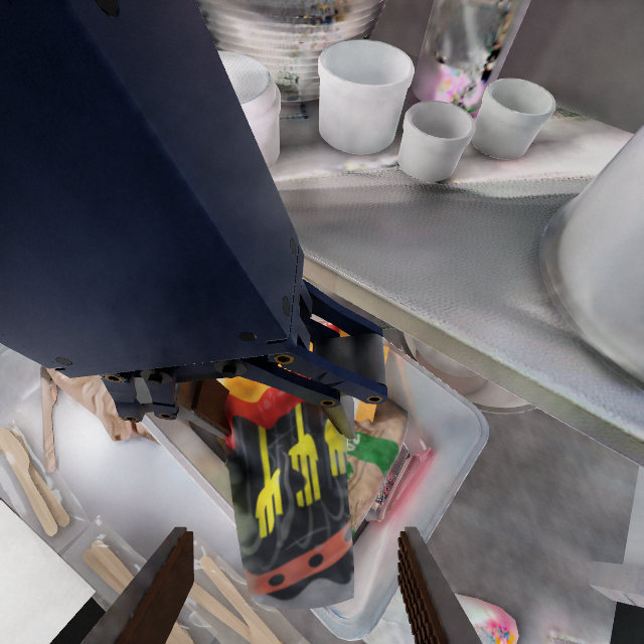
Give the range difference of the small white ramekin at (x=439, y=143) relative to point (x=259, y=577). 8.3 centimeters
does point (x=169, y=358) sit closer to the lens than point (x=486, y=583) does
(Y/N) Y
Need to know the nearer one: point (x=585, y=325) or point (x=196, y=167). point (x=196, y=167)
